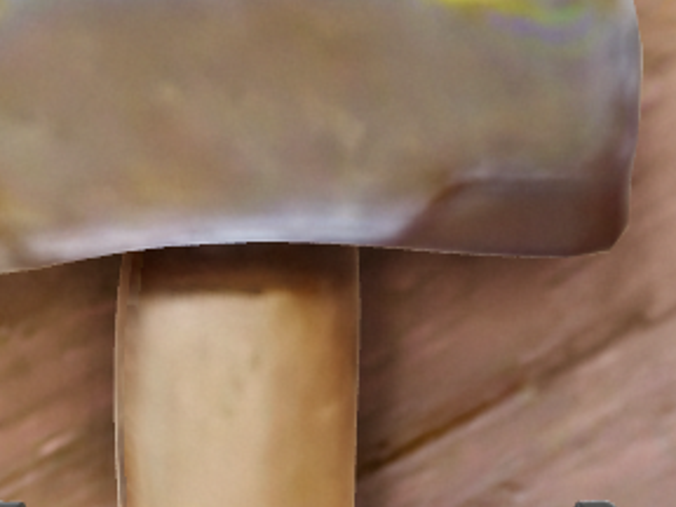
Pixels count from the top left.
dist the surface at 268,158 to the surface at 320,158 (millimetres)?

6 millimetres.

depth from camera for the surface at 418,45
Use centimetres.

14.5 centimetres.

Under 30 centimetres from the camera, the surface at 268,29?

Yes.

